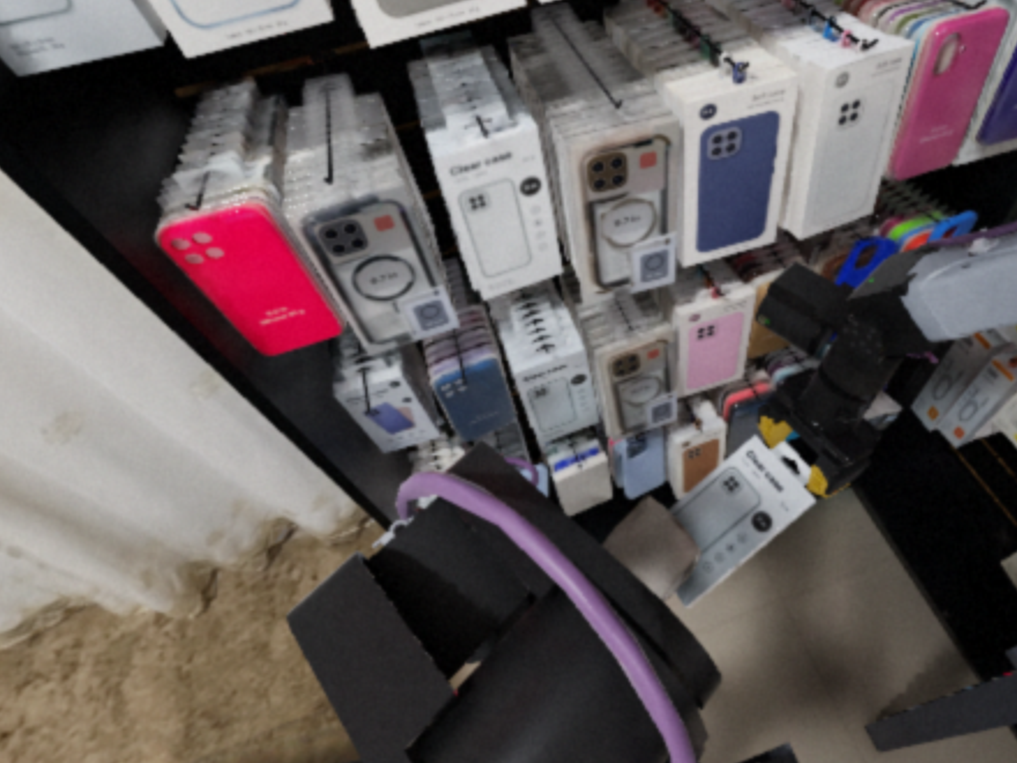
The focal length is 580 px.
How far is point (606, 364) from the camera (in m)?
0.700
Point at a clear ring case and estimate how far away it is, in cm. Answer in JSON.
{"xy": [602, 165], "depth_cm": 48.9}
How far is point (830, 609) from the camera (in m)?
1.208
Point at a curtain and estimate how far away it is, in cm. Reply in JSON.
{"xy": [128, 528], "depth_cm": 113.3}
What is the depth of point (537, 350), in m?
0.693
